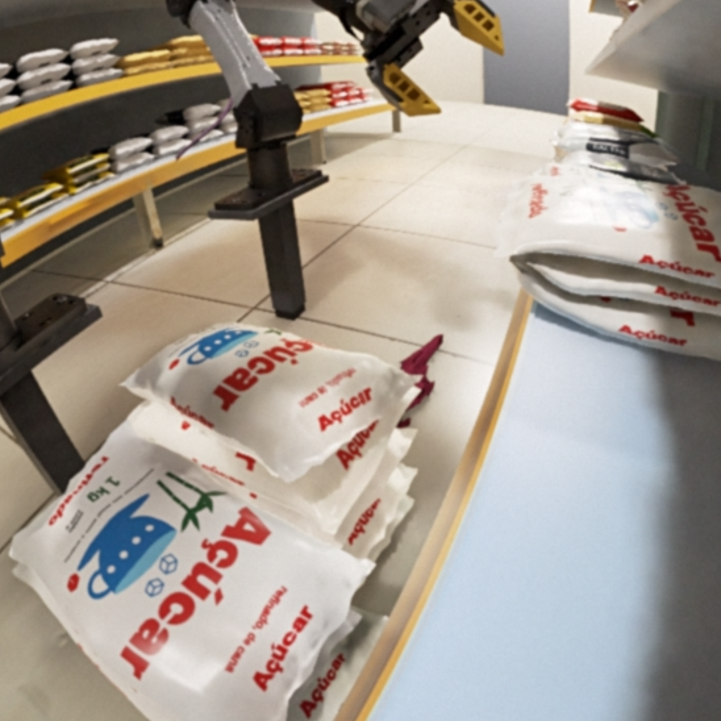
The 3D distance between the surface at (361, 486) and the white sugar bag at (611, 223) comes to 26 cm.
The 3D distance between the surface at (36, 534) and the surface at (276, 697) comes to 20 cm.
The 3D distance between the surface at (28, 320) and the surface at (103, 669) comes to 32 cm.
